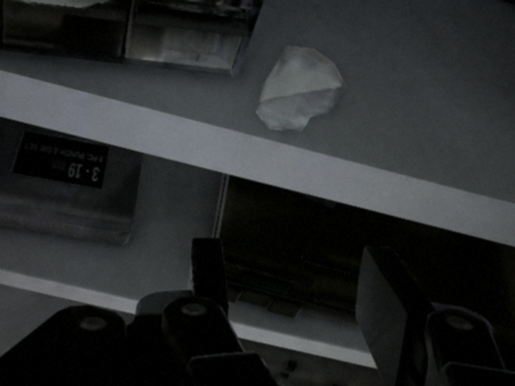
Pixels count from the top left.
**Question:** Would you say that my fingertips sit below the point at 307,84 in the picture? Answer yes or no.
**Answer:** Yes

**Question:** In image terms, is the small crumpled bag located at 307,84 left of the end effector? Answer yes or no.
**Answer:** No

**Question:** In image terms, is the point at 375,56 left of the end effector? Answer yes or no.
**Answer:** No

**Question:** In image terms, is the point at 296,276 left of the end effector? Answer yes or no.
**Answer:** No

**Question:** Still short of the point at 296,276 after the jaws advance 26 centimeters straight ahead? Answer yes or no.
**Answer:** Yes

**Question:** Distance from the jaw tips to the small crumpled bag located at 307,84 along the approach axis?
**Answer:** 26.7 centimeters

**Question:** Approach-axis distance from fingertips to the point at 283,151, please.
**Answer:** 22.4 centimeters

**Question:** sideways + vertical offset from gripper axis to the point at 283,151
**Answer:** Right by 2.7 centimeters, down by 2.4 centimeters

